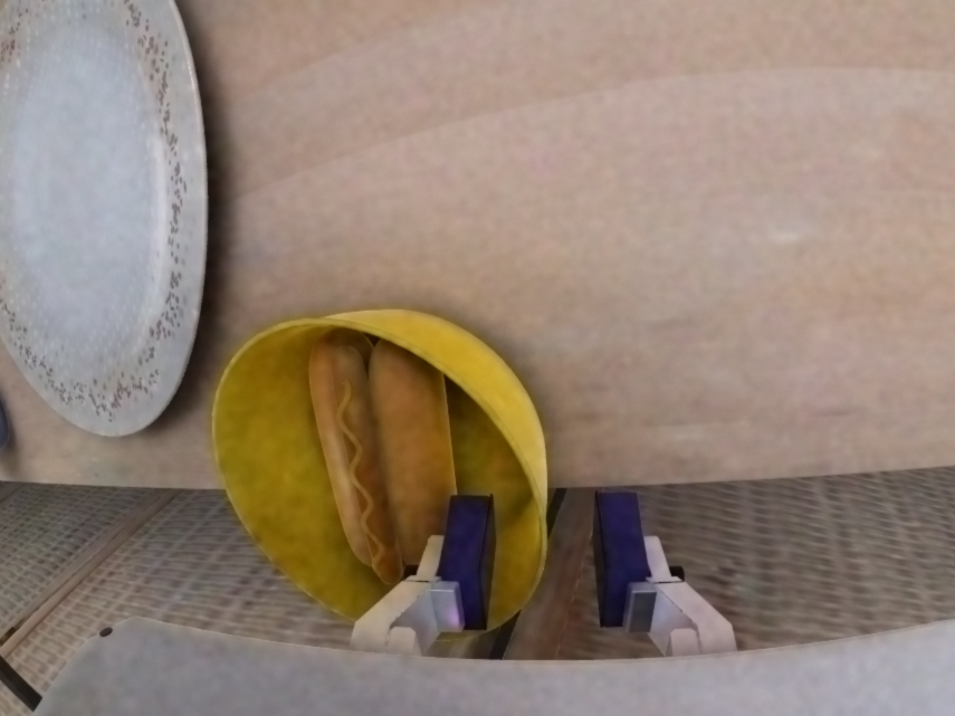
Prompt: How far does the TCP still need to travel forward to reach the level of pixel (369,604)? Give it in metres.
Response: 0.014 meters

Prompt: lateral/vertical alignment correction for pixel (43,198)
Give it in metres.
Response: Left 0.270 meters and up 0.117 meters

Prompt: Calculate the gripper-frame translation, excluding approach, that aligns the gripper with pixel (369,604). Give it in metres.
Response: Left 0.068 meters and down 0.055 meters

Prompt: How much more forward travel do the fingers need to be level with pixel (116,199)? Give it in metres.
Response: 0.079 meters

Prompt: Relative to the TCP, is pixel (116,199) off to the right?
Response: No

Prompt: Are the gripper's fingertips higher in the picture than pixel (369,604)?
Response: Yes

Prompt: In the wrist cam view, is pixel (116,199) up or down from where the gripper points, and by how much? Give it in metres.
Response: Up 0.103 meters

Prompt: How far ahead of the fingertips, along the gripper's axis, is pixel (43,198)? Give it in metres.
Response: 0.097 meters

